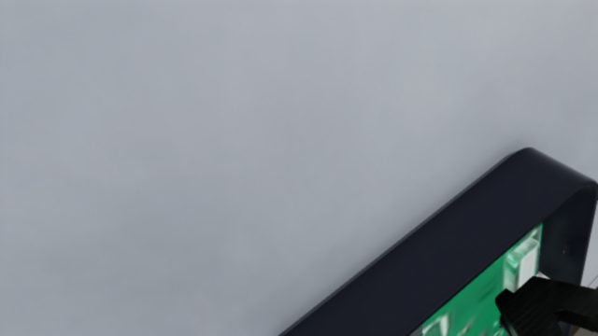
For this image, is the spot at pixel (533, 287) less than 30 cm away from the camera? Return a boolean.

True

For this image, is the spot at pixel (518, 185) less than 20 cm away from the camera? Return a boolean.

True

For this image, is the spot at pixel (428, 323) less than 20 cm away from the camera? Return a boolean.

True

